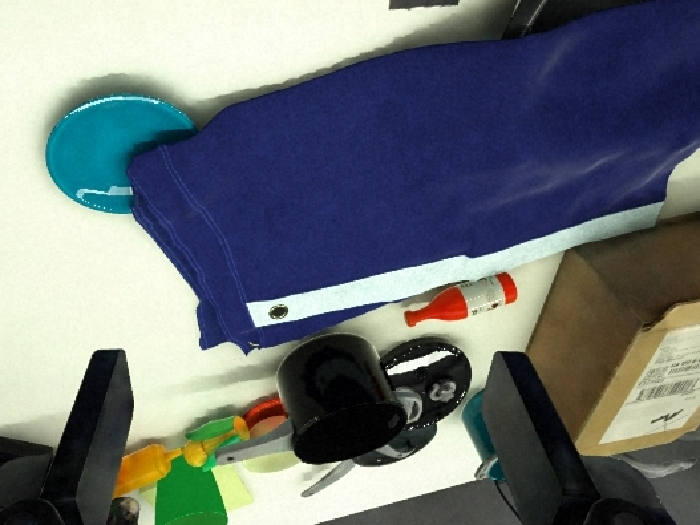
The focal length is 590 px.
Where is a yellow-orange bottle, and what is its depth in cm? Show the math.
Pixel: (140, 476)
Edges: (137, 450), (151, 482)
Size in pixels = sqrt((151 - 137)^2 + (482 - 450)^2) = 35 px
Real size: about 3.5 cm
Depth = focal length * real size / size in pixels = 590 * 3.5 / 35 = 59.0 cm
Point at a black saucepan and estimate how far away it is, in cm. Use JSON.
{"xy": [344, 423], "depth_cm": 61.9}
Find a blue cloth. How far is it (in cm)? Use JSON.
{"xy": [247, 190], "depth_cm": 42.7}
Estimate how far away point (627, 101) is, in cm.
43.9
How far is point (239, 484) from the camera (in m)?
0.734
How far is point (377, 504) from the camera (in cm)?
91.4
